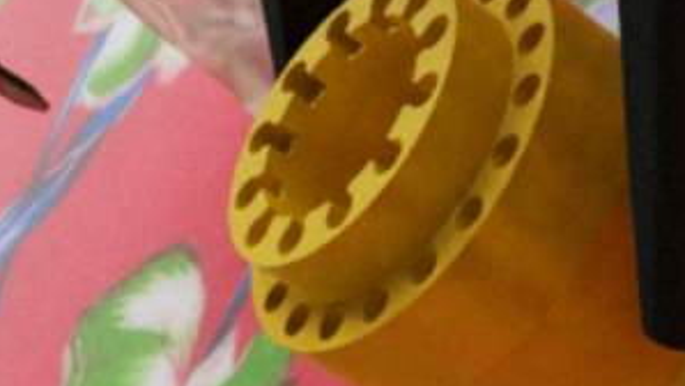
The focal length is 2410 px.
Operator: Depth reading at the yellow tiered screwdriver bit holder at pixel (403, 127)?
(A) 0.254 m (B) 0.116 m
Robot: (A)
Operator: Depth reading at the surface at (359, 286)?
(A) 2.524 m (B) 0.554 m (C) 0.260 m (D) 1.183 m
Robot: (C)
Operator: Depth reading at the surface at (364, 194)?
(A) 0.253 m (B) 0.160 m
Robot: (A)
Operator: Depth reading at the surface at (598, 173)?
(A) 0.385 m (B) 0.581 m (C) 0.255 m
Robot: (C)
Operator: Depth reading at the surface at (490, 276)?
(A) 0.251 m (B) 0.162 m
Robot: (A)
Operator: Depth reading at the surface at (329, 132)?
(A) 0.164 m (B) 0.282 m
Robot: (B)
